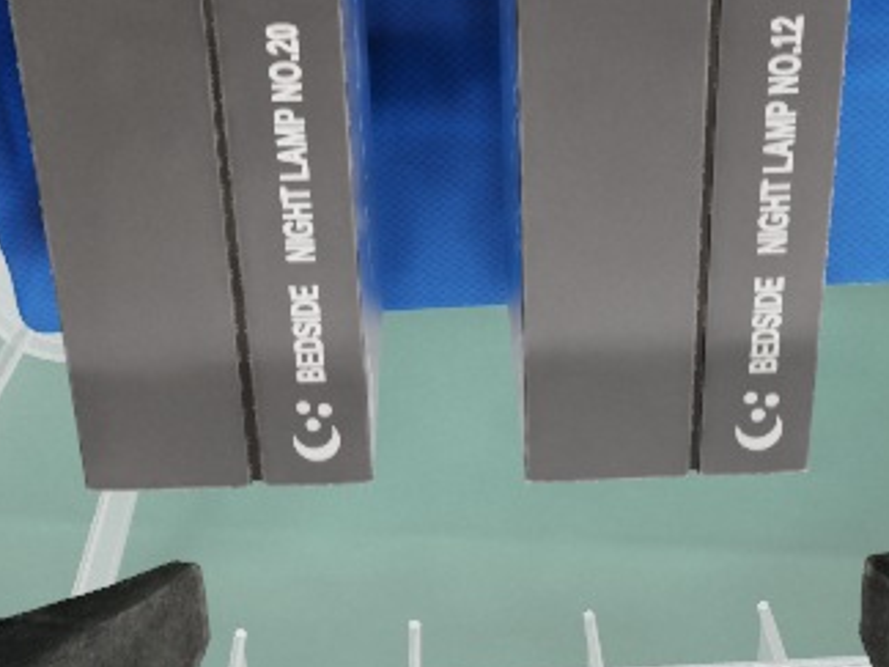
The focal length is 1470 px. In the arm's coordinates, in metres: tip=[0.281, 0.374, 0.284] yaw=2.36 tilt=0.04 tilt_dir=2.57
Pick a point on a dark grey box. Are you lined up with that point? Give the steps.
Dark grey box: at (89, 69)
Going straight down, the gripper lands at: (476, 81)
Gap right in the image ~ -0.063 m
Gap up in the image ~ 0.028 m
Image right, in the arm's axes = (cos(yaw), sin(yaw)) = (cos(2.36), sin(2.36)) = (-0.710, 0.704)
Image up, in the arm's axes = (-sin(yaw), cos(yaw)) = (-0.704, -0.710)
Move = gap right * image right + gap up * image up = -0.063 * (-0.710, 0.704) + 0.028 * (-0.704, -0.710) = (0.025, -0.064) m
New position = tip + move = (0.281, 0.374) + (0.025, -0.064) = (0.306, 0.310) m
Distance to move = sqrt(0.025**2 + (-0.064)**2) = 0.069 m
Lined up (within 0.02 m)? 0.069 >= 0.02, so no
